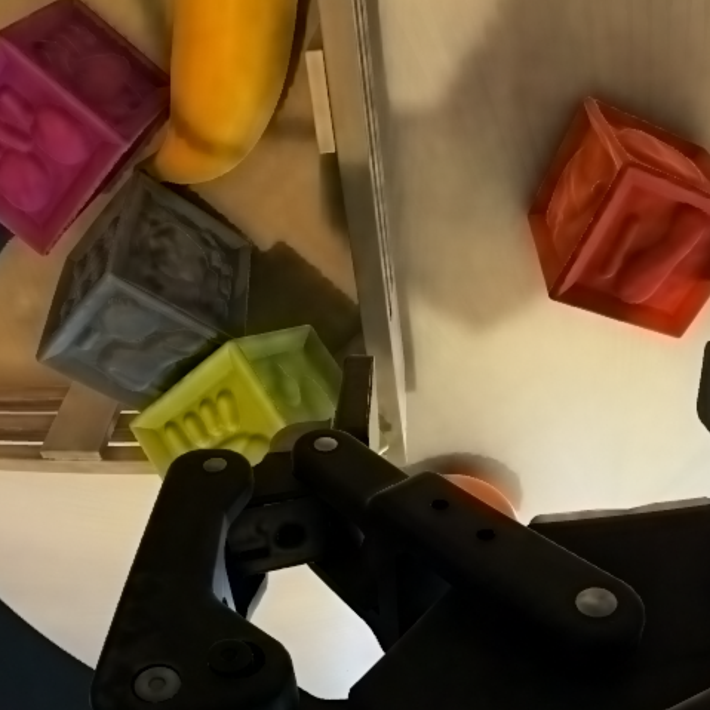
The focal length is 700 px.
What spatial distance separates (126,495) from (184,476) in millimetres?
298

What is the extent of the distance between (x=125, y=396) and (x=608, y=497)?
0.862 ft

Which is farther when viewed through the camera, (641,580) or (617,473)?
(617,473)

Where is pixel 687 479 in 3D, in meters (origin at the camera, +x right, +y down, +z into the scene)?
(0.184, 0.074, 0.358)

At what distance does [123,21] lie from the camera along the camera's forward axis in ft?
0.69

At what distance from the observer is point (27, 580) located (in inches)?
18.34

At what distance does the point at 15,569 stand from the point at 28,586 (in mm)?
22

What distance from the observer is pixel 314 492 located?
11.4 cm

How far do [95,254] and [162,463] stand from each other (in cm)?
7.4

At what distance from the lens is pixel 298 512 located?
0.381ft

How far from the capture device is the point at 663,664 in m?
0.07

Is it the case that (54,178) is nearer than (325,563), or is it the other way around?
(325,563)

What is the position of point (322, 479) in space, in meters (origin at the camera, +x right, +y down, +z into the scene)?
(-0.005, 0.020, 0.111)

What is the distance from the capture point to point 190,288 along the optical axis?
227mm

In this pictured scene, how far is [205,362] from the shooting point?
0.21m

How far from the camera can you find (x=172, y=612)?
0.08 metres

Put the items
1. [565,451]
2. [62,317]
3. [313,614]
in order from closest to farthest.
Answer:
[62,317], [565,451], [313,614]
